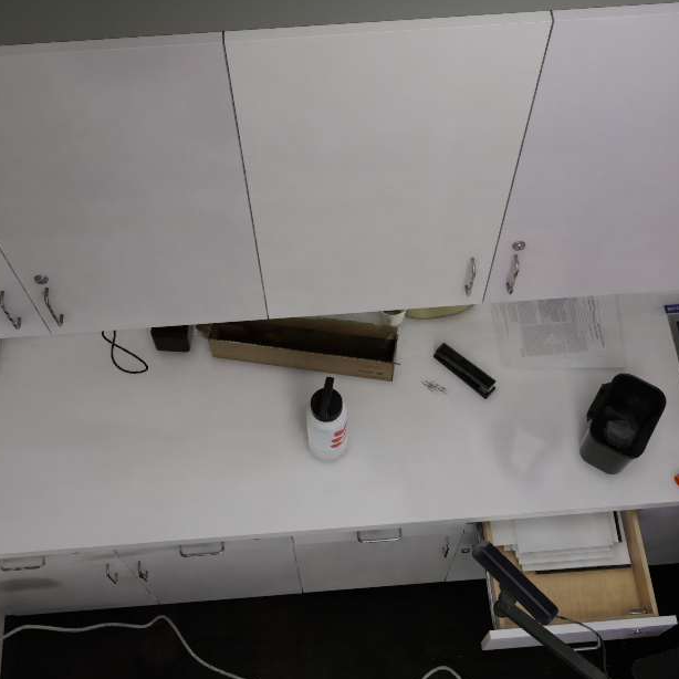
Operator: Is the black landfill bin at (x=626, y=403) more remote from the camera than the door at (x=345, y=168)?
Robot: yes
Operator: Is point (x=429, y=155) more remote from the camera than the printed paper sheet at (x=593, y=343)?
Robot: no
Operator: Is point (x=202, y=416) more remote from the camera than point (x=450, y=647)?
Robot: no
